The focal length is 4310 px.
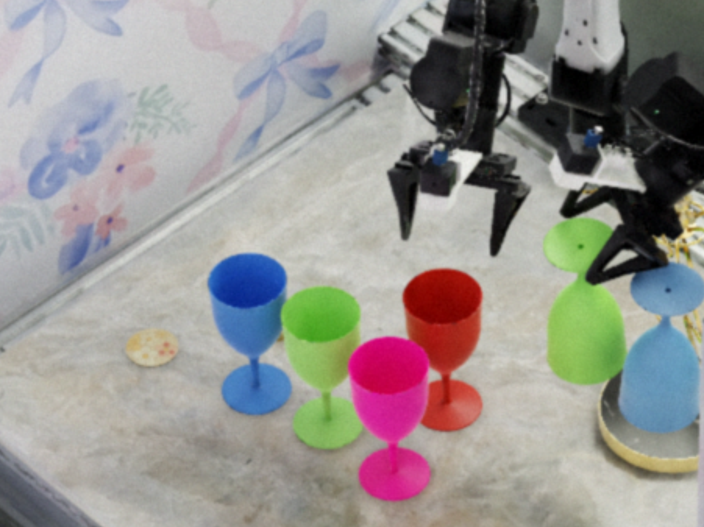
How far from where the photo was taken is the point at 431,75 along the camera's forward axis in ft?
14.231

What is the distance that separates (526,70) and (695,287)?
0.744m

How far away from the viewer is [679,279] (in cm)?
426.8

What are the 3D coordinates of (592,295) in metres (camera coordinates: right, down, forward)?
(0.242, 0.032, 4.345)

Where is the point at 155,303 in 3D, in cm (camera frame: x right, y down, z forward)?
(-21.5, 4.3, 470.7)

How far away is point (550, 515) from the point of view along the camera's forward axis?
4.465m

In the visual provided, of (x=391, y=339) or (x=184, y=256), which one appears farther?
(x=184, y=256)

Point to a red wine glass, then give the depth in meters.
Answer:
(436,306), 4.524 meters

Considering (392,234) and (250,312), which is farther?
(392,234)

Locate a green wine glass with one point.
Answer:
[597, 342]

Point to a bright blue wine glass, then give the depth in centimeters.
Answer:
(259, 304), 456.0 centimeters

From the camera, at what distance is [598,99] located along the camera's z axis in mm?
4722

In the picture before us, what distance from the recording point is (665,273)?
4.274m

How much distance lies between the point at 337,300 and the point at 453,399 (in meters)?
0.185

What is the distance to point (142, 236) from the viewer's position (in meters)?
4.840

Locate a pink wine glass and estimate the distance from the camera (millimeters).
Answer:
(395, 410), 4386 millimeters

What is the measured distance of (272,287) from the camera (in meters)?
4.541

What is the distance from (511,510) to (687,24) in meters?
0.774

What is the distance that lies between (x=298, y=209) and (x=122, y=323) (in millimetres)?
254

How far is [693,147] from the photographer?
4.117 m
